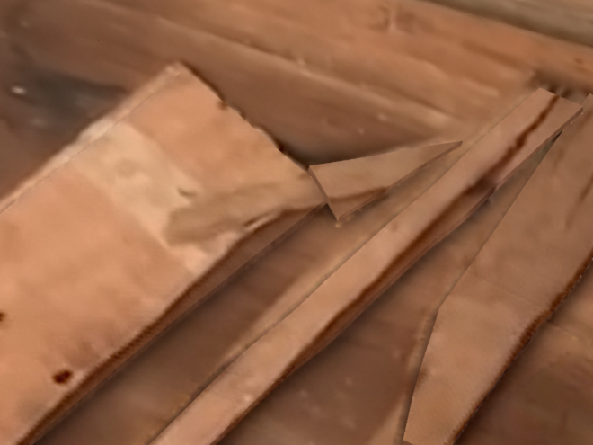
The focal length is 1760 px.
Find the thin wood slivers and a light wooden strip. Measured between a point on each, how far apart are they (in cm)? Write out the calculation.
Thin wood slivers: at (488, 295), depth ≈ 35.5 cm
Light wooden strip: at (31, 344), depth ≈ 34.4 cm
Offset across the image ≈ 9.1 cm
Depth offset = 35.5 - 34.4 = 1.1 cm
Total distance = sqrt(offset across the image^2 + depth offset^2) = sqrt(9.1^2 + 1.1^2) = 9.2 cm
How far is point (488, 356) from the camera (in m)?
0.35
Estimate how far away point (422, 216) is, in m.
0.36
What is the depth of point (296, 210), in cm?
36.4
